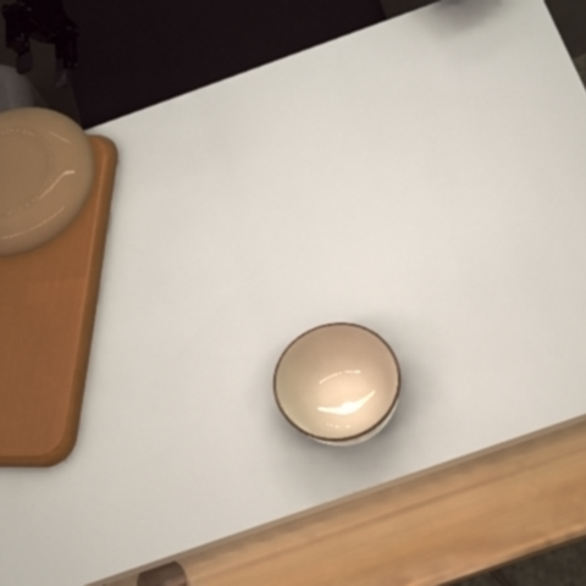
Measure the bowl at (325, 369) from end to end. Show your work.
Physical size: about 11.6 cm
Edges: (273, 383), (400, 383)
Size in pixels = 400 - 273 = 127 px
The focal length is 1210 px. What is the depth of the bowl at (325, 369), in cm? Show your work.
Distance from the camera = focal length * physical size / size in pixels = 1210 * 11.6 / 127 = 110.5 cm
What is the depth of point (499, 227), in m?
1.20
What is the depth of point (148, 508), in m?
1.15
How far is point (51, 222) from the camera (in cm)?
126.5
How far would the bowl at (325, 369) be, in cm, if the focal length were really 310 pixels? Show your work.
Distance from the camera = focal length * physical size / size in pixels = 310 * 11.6 / 127 = 28.3 cm
